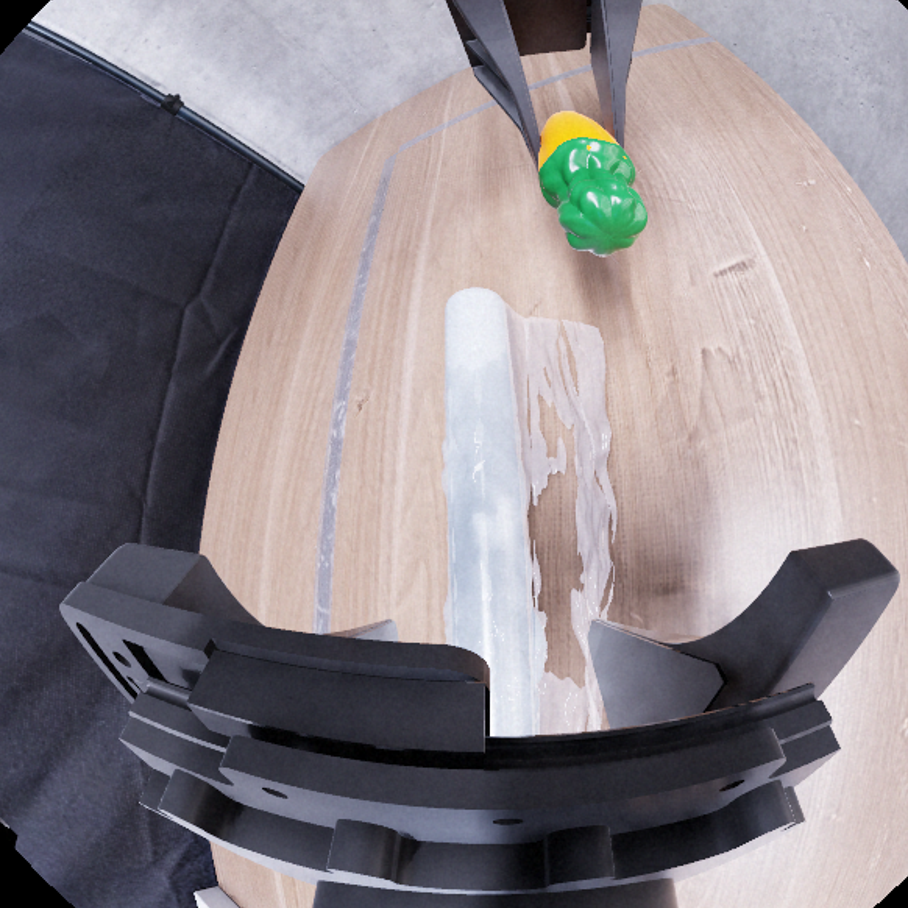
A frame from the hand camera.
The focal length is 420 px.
Q1. what's the forward distance to the orange toy carrot from the fingertips along the approach axis
A rough figure will do.
A1. about 6cm

Q2. In the wrist camera image, what side-to-side and up-down translation aligns the tool tip with the orange toy carrot? A rough figure will do.
A2. right 3cm, then up 17cm

Q3. Please estimate how far the spot at <874, 531> lies ahead of the gripper tips along its pointing axis. A rough figure will do.
A3. about 1cm

Q4. Up or down, in the image from the gripper's camera, to point the fingers at the spot at <874, 531>?
A4. up

Q5. Report the distance the spot at <660, 563> lies ahead of the fingertips along the gripper's heading. A rough figure will do.
A5. about 5cm

Q6. how far forward must the claw go to be level with the spot at <379, 602>
A rough figure will do.
A6. about 10cm

Q7. On which side, left or right, of the fingers is the spot at <660, 563>?
A7. right

